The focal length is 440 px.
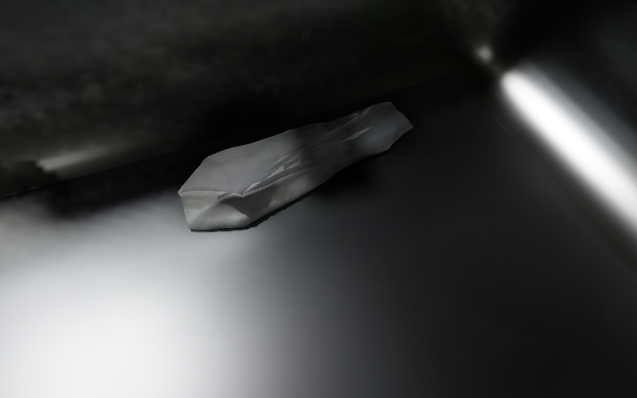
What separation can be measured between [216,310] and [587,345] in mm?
110

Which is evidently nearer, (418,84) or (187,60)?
(187,60)

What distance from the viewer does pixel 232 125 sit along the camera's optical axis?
0.517 feet

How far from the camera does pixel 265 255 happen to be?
13.2 cm

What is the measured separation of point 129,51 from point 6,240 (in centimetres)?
6.9

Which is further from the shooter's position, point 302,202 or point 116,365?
point 302,202

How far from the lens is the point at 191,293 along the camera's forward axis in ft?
0.40

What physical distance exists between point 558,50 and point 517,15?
0.02 m

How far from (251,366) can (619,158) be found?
14.8 centimetres

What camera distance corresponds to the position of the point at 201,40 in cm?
15.3

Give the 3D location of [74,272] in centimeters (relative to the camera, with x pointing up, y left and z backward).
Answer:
(-2.0, 6.7, -12.0)

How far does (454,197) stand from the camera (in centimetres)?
15.5

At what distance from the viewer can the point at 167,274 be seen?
0.12 m

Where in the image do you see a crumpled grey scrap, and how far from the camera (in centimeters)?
[238,182], 12.8 centimeters

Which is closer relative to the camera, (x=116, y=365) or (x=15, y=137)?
(x=116, y=365)

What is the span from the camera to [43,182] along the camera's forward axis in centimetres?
13.4

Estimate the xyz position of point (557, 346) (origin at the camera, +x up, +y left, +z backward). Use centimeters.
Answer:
(-4.4, -7.1, -13.0)

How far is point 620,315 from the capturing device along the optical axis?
137 millimetres
